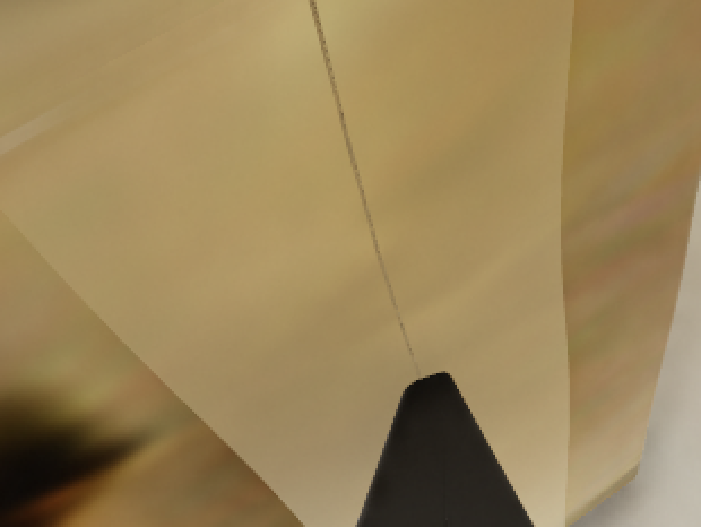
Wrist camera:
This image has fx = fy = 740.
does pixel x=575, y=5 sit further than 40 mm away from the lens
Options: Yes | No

Yes

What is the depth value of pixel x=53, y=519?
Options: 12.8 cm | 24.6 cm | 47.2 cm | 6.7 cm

6.7 cm

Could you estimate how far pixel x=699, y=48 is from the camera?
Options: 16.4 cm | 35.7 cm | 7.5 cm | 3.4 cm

7.5 cm

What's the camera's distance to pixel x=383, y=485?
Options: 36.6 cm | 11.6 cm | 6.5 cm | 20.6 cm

6.5 cm

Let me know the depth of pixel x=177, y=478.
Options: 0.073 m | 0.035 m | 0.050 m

0.073 m

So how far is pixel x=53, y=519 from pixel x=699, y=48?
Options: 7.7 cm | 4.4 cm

7.7 cm

